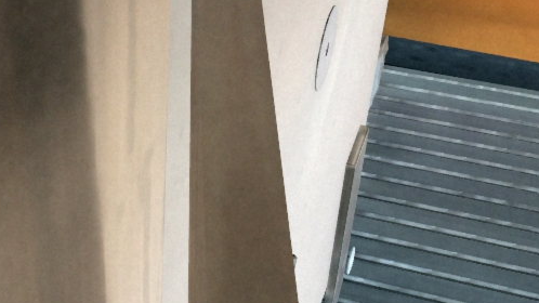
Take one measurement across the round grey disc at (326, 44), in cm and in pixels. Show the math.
Physical size: about 9.5 cm
Edges: (317, 91), (335, 5)
Size in pixels = sqrt((335 - 317)^2 + (91 - 5)^2) = 88 px
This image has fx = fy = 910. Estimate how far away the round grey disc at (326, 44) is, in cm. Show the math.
Distance from the camera = focal length * physical size / size in pixels = 910 * 9.5 / 88 = 98.2 cm
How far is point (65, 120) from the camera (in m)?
0.217
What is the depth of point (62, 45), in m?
0.205
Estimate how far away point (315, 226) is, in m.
1.336
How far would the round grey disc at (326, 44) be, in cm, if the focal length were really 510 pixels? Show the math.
Distance from the camera = focal length * physical size / size in pixels = 510 * 9.5 / 88 = 55.1 cm
